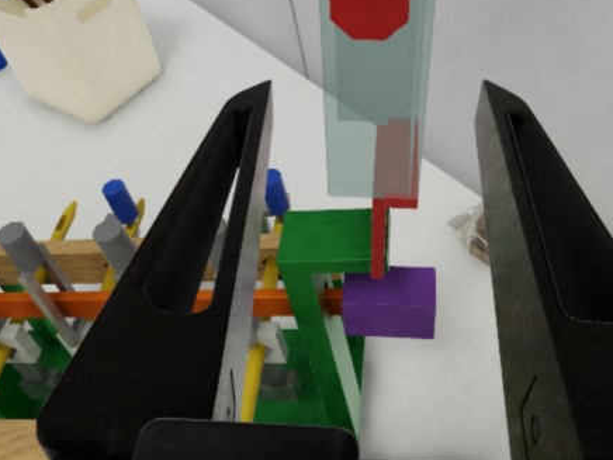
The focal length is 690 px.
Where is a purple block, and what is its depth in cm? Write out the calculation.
Position in the image: (408, 311)
Edge pixels: (342, 302), (435, 302)
Size in the image = 435 - 342 = 93 px
Physical size ~ 3.8 cm
Depth = focal length * physical size / size in the image = 690 * 3.8 / 93 = 28.2 cm
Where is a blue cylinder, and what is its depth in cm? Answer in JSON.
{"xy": [115, 199], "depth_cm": 37.2}
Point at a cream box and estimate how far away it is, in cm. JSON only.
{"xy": [113, 56], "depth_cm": 60.2}
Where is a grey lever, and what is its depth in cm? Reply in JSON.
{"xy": [28, 252], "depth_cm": 28.9}
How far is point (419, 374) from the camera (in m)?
0.393
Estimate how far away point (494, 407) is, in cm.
37.2
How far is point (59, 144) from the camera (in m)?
0.606
